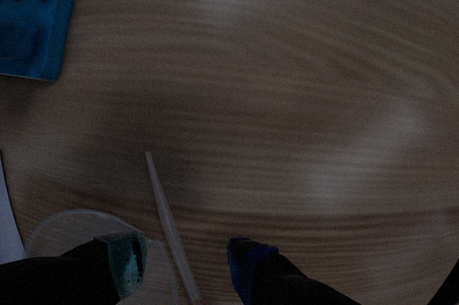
Along the approach axis only, how far from the fingertips to the clear dropper at (x=191, y=290) in millimetres? Answer in JSON.
Answer: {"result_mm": 16}
Report the horizontal and vertical correction that brings the gripper in line with the clear dropper at (x=191, y=290). (in millimetres) Answer in JSON. Use signs: + is right and down.
Answer: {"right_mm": -4, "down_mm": 50}
The point at (x=342, y=199) is how far from the camera in millimetres? Answer in JSON.
Answer: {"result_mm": 123}
As the gripper's camera sees it, which way, up or down, to aim at the point at (x=342, y=199)? Answer in JSON.
Answer: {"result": "up"}
